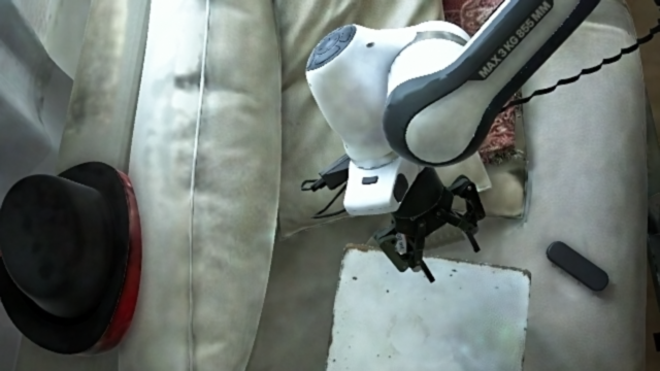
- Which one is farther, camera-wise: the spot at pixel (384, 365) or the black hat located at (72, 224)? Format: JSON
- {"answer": "spot at pixel (384, 365)"}
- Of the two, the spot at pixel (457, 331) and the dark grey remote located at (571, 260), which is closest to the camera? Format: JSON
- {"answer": "spot at pixel (457, 331)"}
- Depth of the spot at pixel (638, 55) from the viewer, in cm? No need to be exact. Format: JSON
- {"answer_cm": 134}
